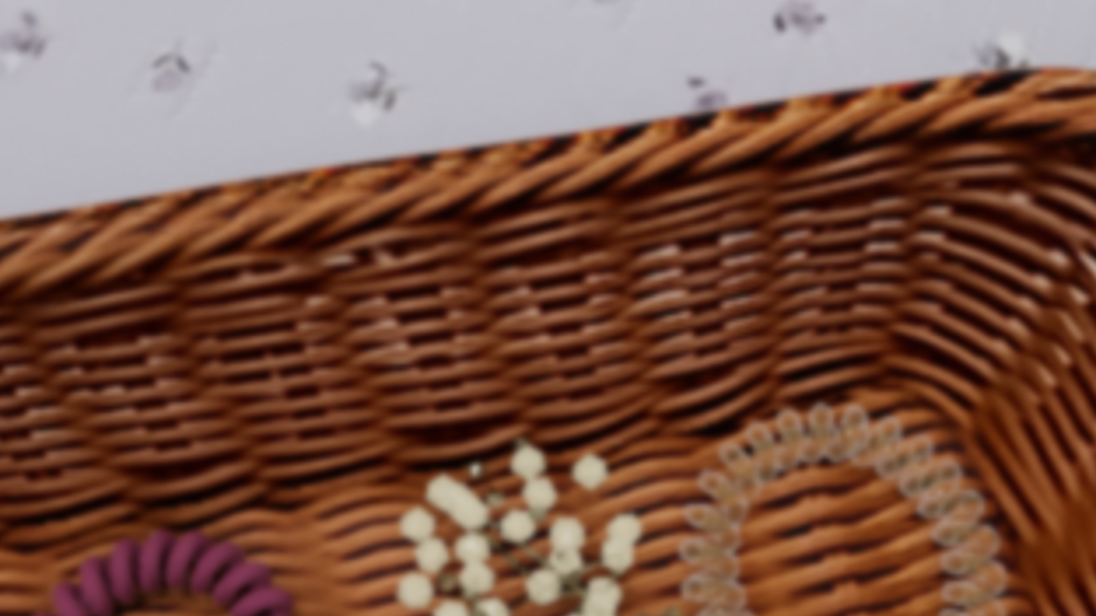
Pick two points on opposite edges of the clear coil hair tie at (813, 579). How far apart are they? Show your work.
Physical size ≈ 5.2 cm
Edges: (697, 600), (997, 546)
Apparent size = √((997 − 697)² + (600 − 546)²) = 305 px
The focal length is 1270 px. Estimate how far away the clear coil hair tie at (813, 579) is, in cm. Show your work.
Distance from the camera = focal length × physical size / apparent size = 1270 × 5.2 / 305 = 21.7 cm
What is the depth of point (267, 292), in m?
0.20
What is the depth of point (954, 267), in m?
0.22
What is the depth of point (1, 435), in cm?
21.3
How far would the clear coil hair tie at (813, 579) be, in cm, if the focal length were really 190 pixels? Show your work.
Distance from the camera = focal length × physical size / apparent size = 190 × 5.2 / 305 = 3.2 cm
